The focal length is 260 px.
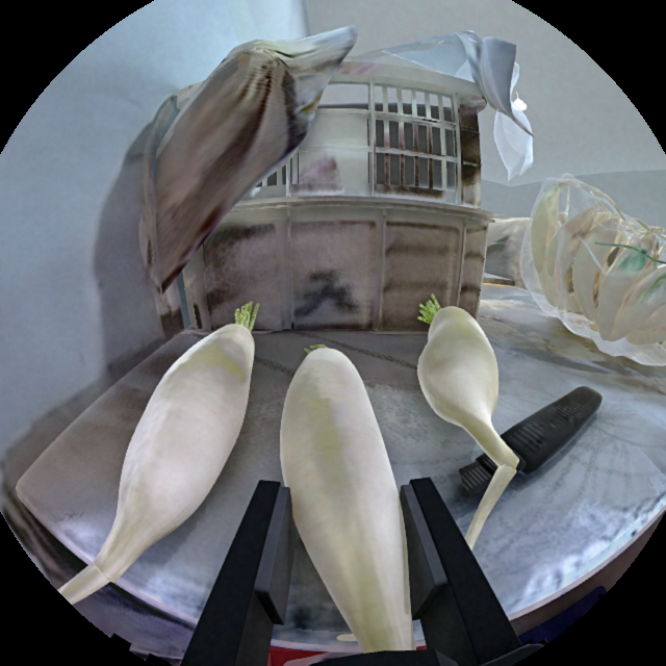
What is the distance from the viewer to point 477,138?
22.5 cm

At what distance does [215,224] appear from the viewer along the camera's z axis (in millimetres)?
242

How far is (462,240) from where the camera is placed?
0.892 feet

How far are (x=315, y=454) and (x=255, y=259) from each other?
0.257 metres

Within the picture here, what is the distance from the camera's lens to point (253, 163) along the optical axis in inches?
8.35

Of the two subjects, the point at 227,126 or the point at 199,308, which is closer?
the point at 227,126

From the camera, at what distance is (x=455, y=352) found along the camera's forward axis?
0.471ft

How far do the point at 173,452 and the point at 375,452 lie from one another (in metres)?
0.073

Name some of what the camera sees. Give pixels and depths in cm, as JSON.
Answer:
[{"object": "plastic crate", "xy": [253, 113], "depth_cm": 18.1}, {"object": "black utility knife", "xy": [565, 423], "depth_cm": 11.2}, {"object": "plastic bags", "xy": [512, 143], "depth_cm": 18.3}, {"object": "bagged white radish", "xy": [540, 245], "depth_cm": 27.9}]

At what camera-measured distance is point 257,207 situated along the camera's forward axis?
0.834ft

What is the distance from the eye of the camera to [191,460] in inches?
3.16

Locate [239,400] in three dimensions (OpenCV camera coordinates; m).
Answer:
(-0.050, 0.036, 0.132)

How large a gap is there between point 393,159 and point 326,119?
0.310 ft

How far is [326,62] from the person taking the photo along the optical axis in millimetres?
178

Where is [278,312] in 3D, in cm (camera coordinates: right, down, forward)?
(-6.6, -2.5, 31.1)

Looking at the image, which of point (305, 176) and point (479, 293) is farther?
point (479, 293)

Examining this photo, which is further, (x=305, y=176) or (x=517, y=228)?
(x=517, y=228)

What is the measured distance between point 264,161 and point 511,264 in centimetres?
86.5
